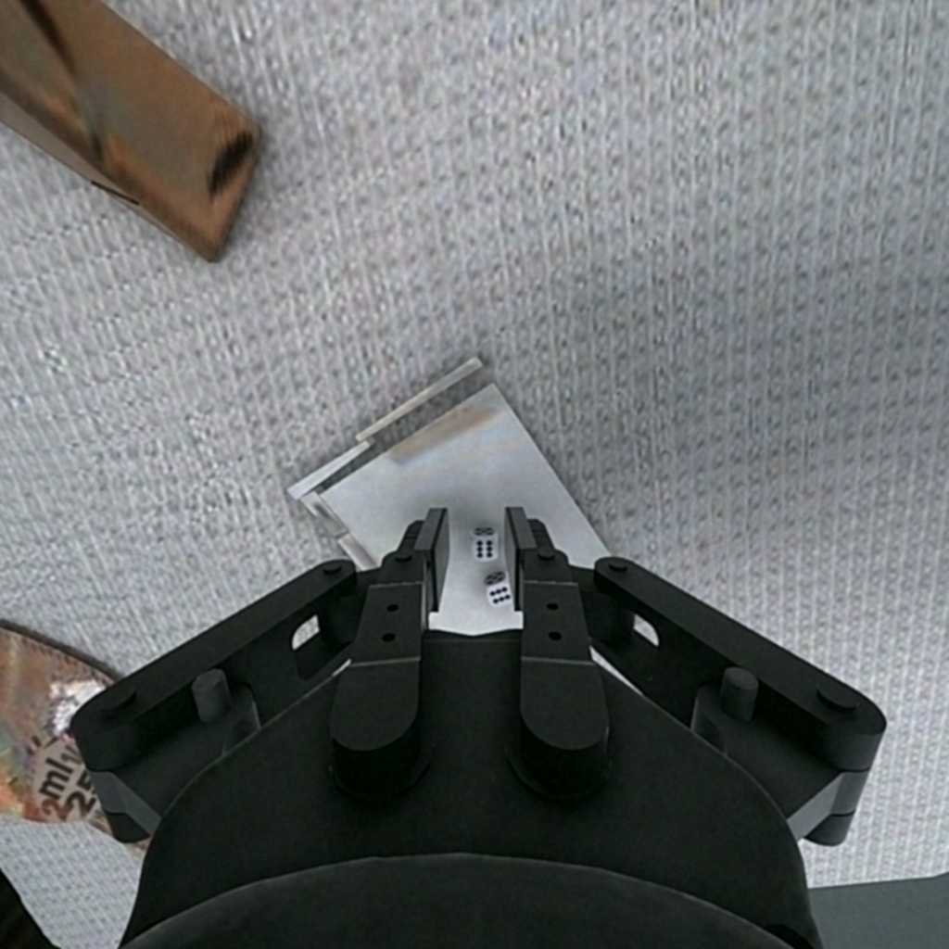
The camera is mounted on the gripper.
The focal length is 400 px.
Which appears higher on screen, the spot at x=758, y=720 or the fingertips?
The fingertips
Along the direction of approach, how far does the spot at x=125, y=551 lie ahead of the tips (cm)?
3.5 centimeters
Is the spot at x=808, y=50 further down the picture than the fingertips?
Nope
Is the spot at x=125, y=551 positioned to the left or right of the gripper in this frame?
Left
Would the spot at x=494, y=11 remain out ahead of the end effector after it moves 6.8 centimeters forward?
Nope
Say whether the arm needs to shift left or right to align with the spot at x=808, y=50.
Right
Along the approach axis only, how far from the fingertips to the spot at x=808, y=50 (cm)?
3.6 centimeters
